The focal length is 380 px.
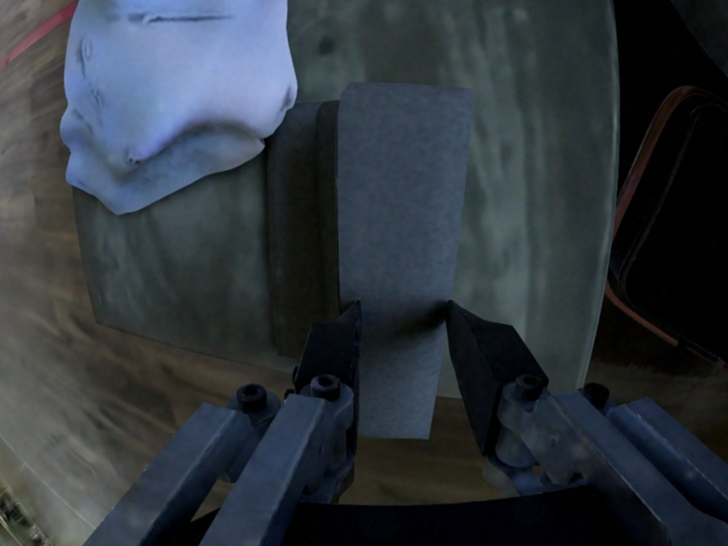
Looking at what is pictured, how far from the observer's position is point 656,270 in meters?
0.467

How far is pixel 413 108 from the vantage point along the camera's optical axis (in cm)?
10.7

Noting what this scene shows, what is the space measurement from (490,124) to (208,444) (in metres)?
0.170

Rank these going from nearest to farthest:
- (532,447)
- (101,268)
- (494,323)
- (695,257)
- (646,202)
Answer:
(532,447) → (494,323) → (101,268) → (646,202) → (695,257)

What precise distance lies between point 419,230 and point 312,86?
0.116m

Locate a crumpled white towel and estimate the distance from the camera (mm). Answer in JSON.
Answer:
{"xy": [165, 96], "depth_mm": 147}

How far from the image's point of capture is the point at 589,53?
13.6cm

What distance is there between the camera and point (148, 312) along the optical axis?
0.889 ft

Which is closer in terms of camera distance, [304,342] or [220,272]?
[304,342]

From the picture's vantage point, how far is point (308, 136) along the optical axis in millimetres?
174

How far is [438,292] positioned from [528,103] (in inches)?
4.14

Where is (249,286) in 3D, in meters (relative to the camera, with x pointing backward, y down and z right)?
(-0.230, 0.009, -0.072)

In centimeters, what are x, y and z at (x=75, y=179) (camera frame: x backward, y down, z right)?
(-22.6, -6.8, -22.2)

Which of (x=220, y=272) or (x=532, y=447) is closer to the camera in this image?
(x=532, y=447)

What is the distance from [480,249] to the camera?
181mm

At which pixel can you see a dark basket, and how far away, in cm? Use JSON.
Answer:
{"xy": [656, 240], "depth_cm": 45.5}

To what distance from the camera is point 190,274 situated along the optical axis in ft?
0.799

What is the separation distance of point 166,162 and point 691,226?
667mm

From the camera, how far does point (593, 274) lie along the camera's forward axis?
167 millimetres
